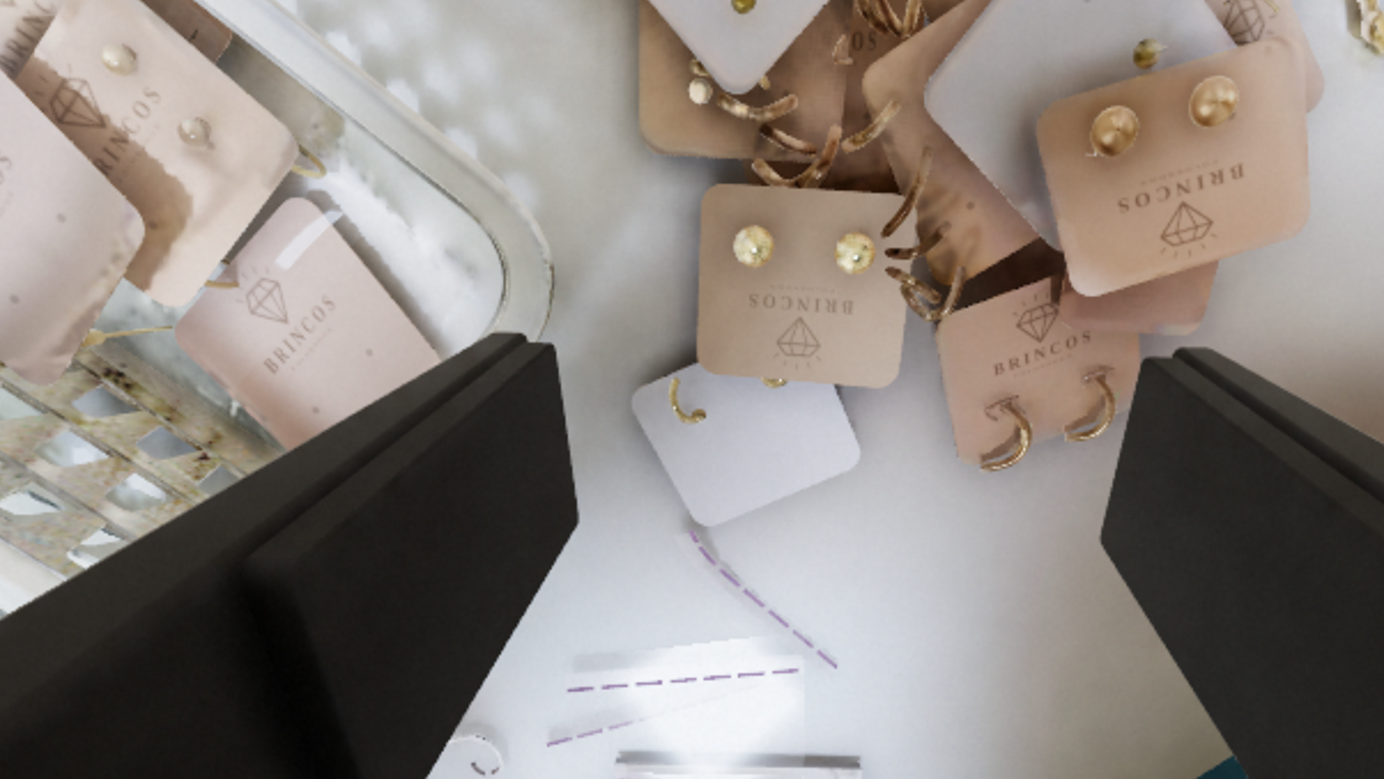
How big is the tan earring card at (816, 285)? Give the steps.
Physical size ~ 4.8 cm
Endpoints: (699, 279), (901, 291)
Apparent size = sqrt((901 - 699)**2 + (291 - 279)**2) = 202 px
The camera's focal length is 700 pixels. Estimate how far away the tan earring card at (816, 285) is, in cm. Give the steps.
Distance = focal length * physical size / apparent size = 700 * 4.8 / 202 = 16.6 cm
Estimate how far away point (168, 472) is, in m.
0.166
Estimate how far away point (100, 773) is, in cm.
3.1
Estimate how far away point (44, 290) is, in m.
0.141
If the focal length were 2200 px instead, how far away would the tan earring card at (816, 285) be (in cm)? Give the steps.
Distance = focal length * physical size / apparent size = 2200 * 4.8 / 202 = 52.3 cm
